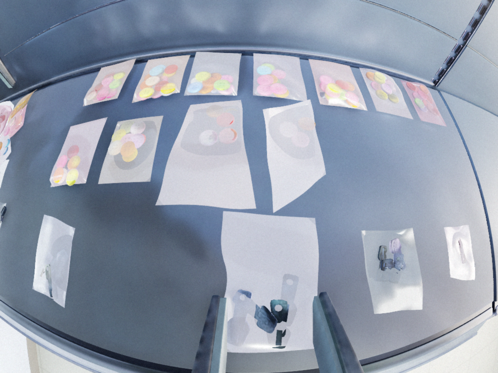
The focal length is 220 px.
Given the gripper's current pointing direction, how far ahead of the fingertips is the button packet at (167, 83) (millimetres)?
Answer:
135 millimetres
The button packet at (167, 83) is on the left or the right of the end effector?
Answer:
Left
